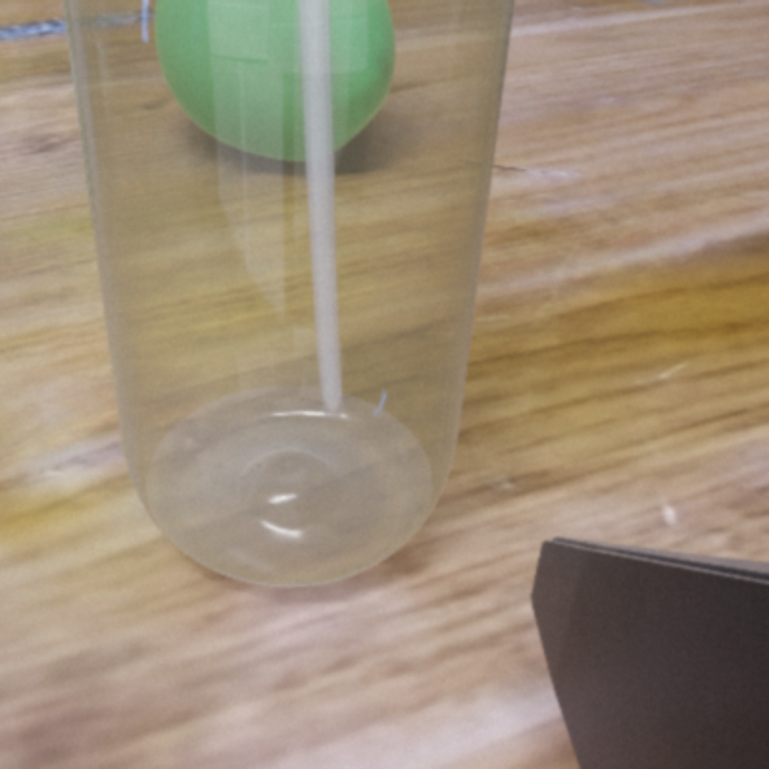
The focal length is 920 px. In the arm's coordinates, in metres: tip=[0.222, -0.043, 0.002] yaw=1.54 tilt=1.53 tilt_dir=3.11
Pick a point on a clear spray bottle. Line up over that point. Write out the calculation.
Clear spray bottle: pixel (293, 172)
Spot straight below the gripper: (261, 696)
Error right in the image ≈ 0.005 m
Error up in the image ≈ 0.015 m
Image right, in the arm's axes = (cos(yaw), sin(yaw)) = (cos(1.54), sin(1.54)) = (0.031, 1.000)
Image up, in the arm's axes = (-sin(yaw), cos(yaw)) = (-1.000, 0.031)
Move = error right × image right + error up × image up = 0.005 × (0.031, 1.000) + 0.015 × (-1.000, 0.031) = (-0.015, 0.005) m
Goal = tip + move = (0.222, -0.043) + (-0.015, 0.005) = (0.207, -0.038) m
Length of the move = √((-0.015)² + 0.005²) = 0.016 m
Lined up to begin with (within 0.02 m)? 0.016 < 0.02, so yes
